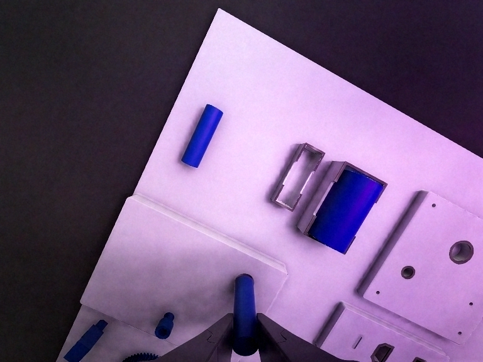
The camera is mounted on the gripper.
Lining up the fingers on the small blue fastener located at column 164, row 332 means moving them 6.7 centimeters left and 2.8 centimeters down.
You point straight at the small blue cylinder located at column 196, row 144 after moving 3.9 centimeters left and 12.4 centimeters up.
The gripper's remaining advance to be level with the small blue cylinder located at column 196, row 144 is 1.2 centimeters.
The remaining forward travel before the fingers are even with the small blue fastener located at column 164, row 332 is 2.6 centimeters.
